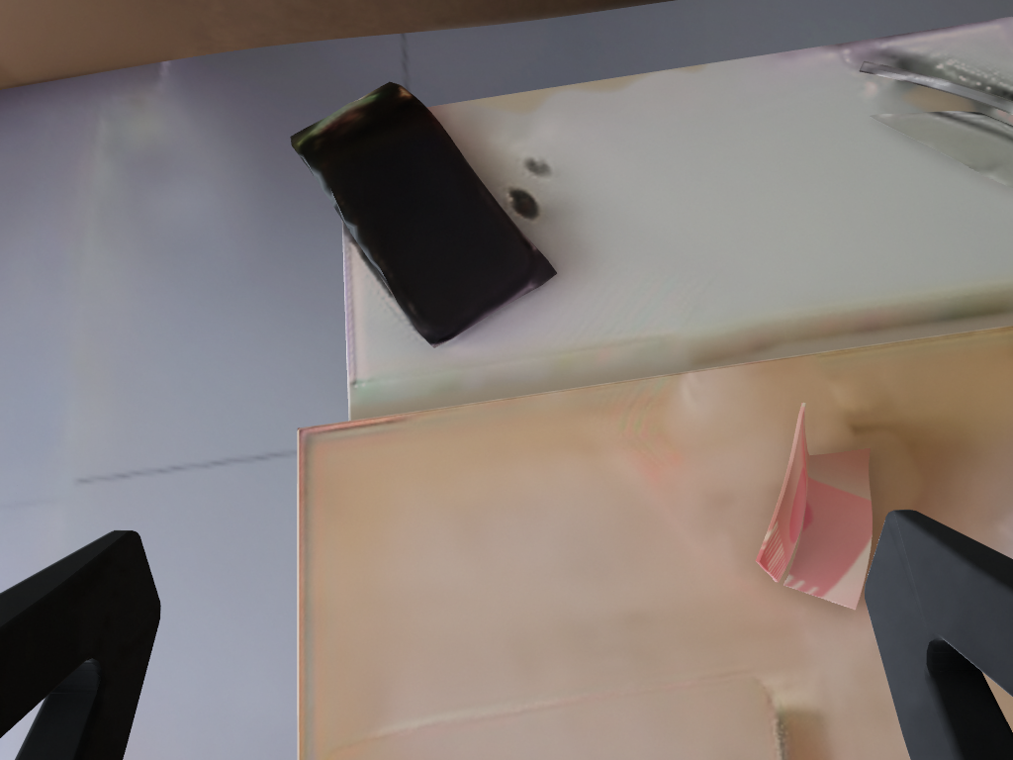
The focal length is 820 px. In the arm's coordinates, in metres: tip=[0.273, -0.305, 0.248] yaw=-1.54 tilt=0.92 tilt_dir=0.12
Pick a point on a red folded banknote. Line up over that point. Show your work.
Red folded banknote: pixel (844, 540)
Where the gripper would land: (581, 654)
Gap right in the image: about 0.113 m
Gap up in the image: about 0.046 m
Image right, in the arm's axes = (cos(yaw), sin(yaw)) = (cos(-1.54), sin(-1.54)) = (0.031, -1.000)
Image up, in the arm's axes = (-sin(yaw), cos(yaw)) = (1.000, 0.031)
Move = gap right * image right + gap up * image up = 0.113 * (0.031, -1.000) + 0.046 * (1.000, 0.031) = (0.050, -0.112) m
Target = tip + move = (0.273, -0.305) + (0.050, -0.112) = (0.323, -0.417) m
Distance to move = sqrt(0.050^2 + (-0.112)^2) = 0.123 m
Lined up already (within 0.02 m)? 0.123 >= 0.02, so no
